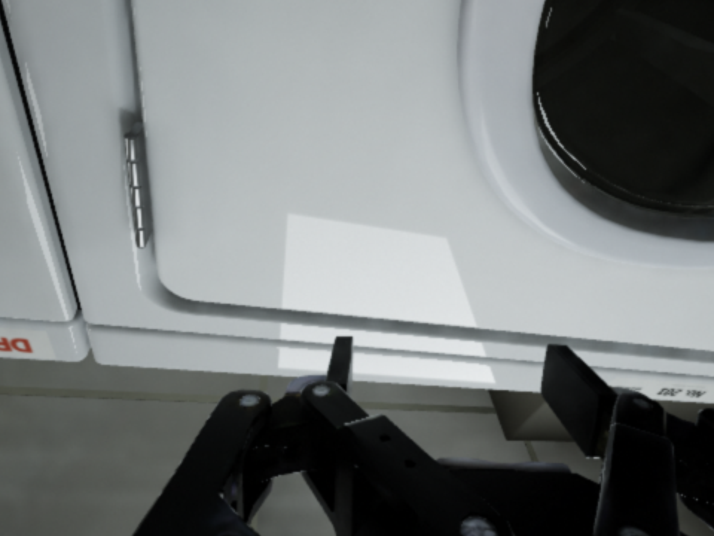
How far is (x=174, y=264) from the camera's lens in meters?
0.25

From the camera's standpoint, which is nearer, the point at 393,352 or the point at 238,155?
the point at 238,155

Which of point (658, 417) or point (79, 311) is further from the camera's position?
point (79, 311)

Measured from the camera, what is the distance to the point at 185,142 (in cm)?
19.8

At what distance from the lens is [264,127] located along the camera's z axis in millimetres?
196

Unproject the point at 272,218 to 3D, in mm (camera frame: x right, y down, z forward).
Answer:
(-46, -28, 233)

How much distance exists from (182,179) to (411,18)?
13.1 cm

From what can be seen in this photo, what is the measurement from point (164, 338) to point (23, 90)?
0.550 ft

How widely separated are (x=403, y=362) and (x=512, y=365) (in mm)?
97

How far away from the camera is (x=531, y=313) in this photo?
312 millimetres

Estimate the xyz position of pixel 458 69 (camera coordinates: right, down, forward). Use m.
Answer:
(0.045, -0.087, 0.182)

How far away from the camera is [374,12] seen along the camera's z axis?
16.7 centimetres

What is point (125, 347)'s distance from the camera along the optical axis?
29.8cm

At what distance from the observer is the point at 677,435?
4.30 inches

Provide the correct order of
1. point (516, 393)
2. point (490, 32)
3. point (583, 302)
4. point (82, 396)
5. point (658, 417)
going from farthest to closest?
point (516, 393) > point (82, 396) > point (583, 302) > point (490, 32) > point (658, 417)

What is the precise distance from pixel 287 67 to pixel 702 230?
0.27 meters

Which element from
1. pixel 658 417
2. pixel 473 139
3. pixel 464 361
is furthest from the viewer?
pixel 464 361

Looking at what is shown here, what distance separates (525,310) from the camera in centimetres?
30.9

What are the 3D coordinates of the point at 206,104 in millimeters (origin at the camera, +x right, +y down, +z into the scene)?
(-67, -72, 187)

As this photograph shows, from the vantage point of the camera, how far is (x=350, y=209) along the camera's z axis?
0.23m

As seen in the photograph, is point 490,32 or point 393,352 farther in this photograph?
point 393,352

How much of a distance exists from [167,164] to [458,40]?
14.6 cm

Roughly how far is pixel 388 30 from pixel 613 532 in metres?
0.18
